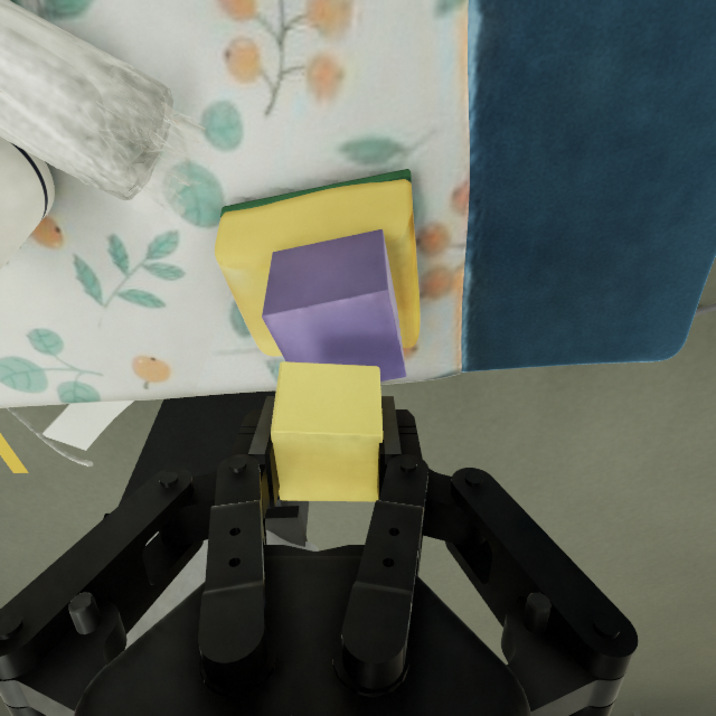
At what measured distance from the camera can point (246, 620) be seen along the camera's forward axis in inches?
3.77

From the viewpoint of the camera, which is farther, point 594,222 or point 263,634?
point 594,222

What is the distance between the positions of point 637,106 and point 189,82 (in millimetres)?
205

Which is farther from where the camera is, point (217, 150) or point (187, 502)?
point (217, 150)

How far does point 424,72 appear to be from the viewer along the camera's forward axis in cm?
22.5

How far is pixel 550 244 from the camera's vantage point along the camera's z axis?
0.279 m

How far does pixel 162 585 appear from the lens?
0.137 metres

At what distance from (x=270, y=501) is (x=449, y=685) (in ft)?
0.275

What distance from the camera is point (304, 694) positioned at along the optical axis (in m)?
0.092

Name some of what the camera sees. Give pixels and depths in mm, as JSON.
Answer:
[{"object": "purple cube", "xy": [360, 320], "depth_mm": 209}, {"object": "yellow cube", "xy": [317, 462], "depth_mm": 165}]

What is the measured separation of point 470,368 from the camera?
335mm

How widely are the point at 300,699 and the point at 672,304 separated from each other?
306 mm

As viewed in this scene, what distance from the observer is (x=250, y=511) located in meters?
0.124

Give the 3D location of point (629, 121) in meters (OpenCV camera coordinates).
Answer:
(0.128, -0.112, 0.239)

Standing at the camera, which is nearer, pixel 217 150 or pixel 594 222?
pixel 217 150

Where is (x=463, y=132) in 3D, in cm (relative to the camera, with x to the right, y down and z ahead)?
(5.0, -10.7, 24.1)

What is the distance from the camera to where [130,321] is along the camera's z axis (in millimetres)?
309

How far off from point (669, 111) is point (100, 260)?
0.299 metres
